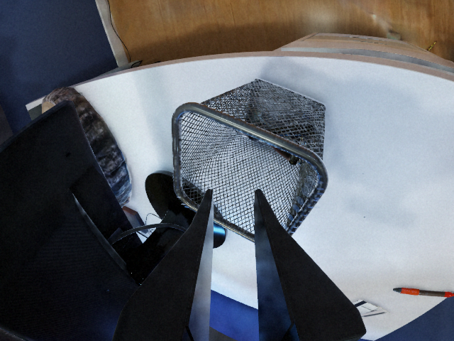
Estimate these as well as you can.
* **planar fingertip move to the pen @ [424, 293] (mm; positive means right and up):** (340, -233)
* **sideways offset of the spot at pixel [25, 244] from fingertips (mm; positive means right):** -213
* **lateral correction for the spot at pixel [316, 79]:** right
* **the spot at pixel [345, 167] lateral displacement from the jaws (mm; use signs: + is right):** 121
* **gripper-frame vertical shift to the spot at pixel [316, 79] (mm; positive means up):** 54
